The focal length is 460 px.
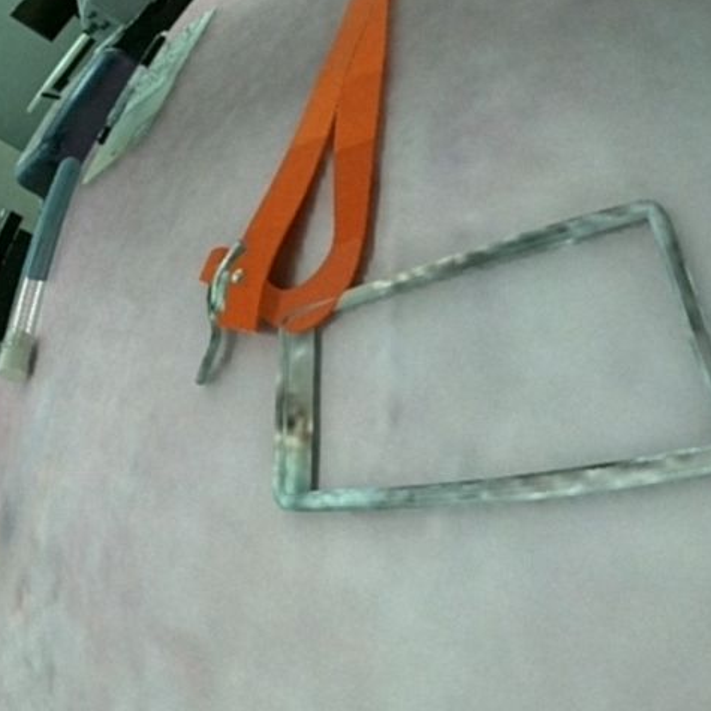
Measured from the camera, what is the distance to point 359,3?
165 millimetres

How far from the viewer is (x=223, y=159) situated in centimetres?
17.7

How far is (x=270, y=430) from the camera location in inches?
4.44

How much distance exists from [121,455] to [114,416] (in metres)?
0.02

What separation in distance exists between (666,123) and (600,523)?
0.09 metres

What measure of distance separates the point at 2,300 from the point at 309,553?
1.835 ft

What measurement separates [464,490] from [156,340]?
0.12 m

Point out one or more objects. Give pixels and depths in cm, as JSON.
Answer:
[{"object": "clear badge holder", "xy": [467, 348], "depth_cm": 9.0}, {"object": "orange lanyard", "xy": [231, 285], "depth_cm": 12.9}, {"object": "blue-grey tube", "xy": [26, 301], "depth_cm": 24.4}]

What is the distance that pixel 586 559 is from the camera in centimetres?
6.6

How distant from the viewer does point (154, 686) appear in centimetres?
10.4

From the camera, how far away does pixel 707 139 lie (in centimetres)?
7.5

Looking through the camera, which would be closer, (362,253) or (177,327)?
(362,253)

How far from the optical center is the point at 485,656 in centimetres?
6.8

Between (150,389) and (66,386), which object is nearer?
(150,389)

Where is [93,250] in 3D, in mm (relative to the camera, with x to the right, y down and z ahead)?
(-149, -62, 231)

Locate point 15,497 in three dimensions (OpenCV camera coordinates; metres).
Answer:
(-0.187, 0.078, 0.197)

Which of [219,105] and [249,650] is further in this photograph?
[219,105]

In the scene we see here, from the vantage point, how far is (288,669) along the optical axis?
0.283 feet
